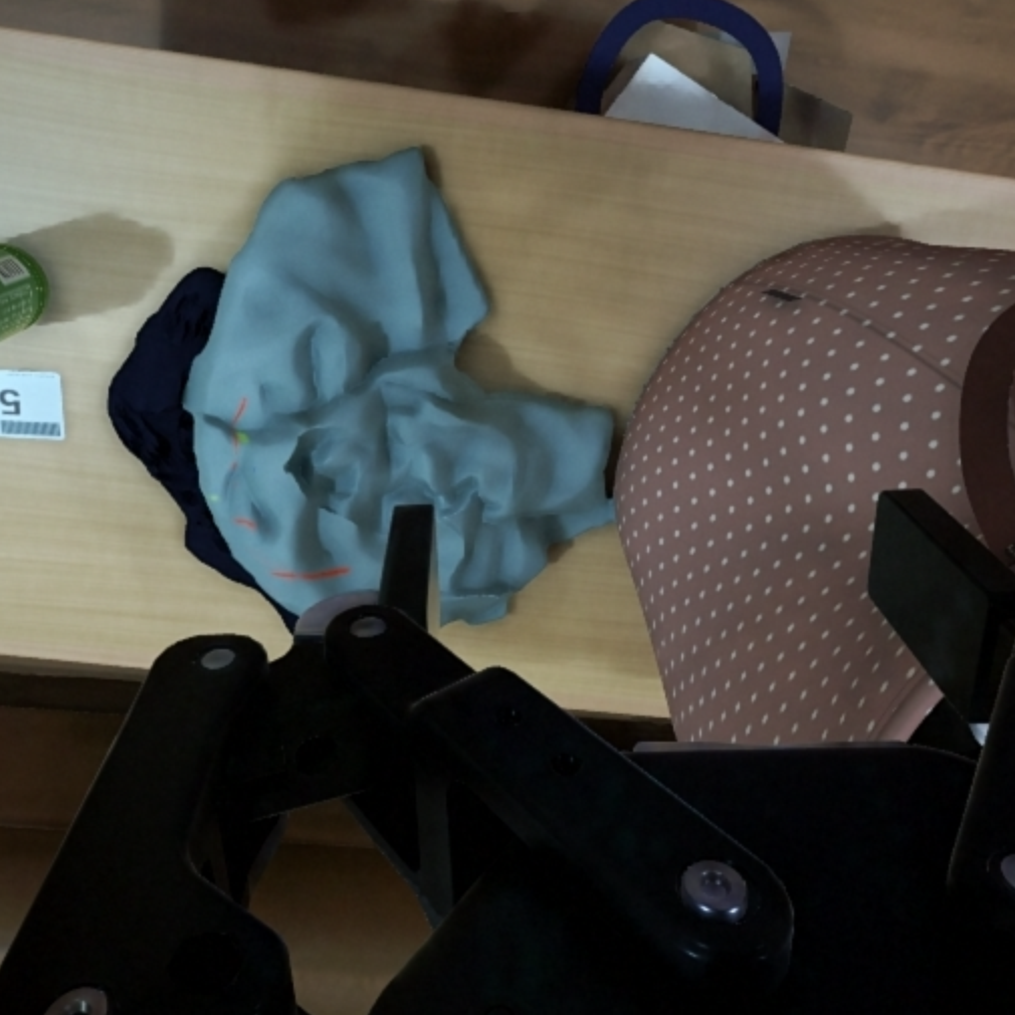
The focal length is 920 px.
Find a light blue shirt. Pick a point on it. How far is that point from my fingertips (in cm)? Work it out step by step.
Where the fingertips would meet: pixel (643, 523), depth ≈ 17.4 cm
Light blue shirt: pixel (358, 276), depth ≈ 65.2 cm
Ahead = object depth − fingertip depth = 65.2 − 17.4 = 47.8 cm
Right of the fingertips ≈ -10.9 cm
Down from the fingertips ≈ -12.6 cm
Distance = √(ahead² + right² + down²) = √(47.8² + (-10.9)² + (-12.6)²) = 50.6 cm
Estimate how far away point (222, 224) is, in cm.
67.3
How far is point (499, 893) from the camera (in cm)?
8.2
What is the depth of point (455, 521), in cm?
66.0
